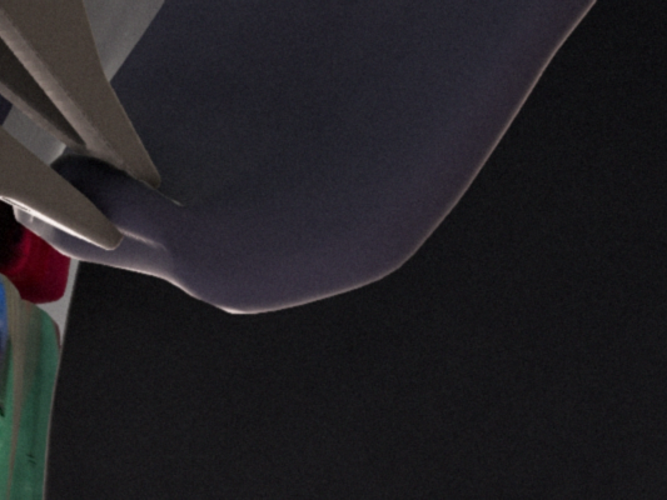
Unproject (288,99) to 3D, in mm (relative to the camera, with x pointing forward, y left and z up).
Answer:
(490, 8, 28)

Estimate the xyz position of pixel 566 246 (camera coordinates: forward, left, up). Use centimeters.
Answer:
(56.9, -5.1, 0.1)

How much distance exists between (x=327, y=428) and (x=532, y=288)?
0.062m

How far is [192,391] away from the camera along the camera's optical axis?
0.640m

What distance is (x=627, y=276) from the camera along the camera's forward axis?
0.552 meters

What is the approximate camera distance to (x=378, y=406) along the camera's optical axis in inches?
23.21

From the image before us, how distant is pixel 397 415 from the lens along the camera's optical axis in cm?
58.4

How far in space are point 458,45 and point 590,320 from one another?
10.3 cm

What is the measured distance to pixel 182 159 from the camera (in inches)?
19.29

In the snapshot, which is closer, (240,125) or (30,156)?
(30,156)

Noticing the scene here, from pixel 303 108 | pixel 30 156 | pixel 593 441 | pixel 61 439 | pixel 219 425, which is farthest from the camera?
pixel 61 439

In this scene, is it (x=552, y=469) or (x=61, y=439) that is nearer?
(x=552, y=469)

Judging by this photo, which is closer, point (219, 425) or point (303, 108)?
point (303, 108)

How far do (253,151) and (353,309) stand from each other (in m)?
0.132

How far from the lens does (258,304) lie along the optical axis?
1.557 ft

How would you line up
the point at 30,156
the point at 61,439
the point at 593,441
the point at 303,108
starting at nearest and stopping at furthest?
the point at 30,156 → the point at 303,108 → the point at 593,441 → the point at 61,439

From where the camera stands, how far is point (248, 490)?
61.0 cm

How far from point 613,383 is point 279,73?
10.3 centimetres

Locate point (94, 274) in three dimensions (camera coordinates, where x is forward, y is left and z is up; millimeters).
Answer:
(690, 63, -6)

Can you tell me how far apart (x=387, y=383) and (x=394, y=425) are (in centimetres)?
1.2

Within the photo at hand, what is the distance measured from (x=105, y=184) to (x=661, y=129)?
146 millimetres

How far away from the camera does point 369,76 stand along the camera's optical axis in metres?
0.481

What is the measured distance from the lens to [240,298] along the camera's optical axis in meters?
0.473
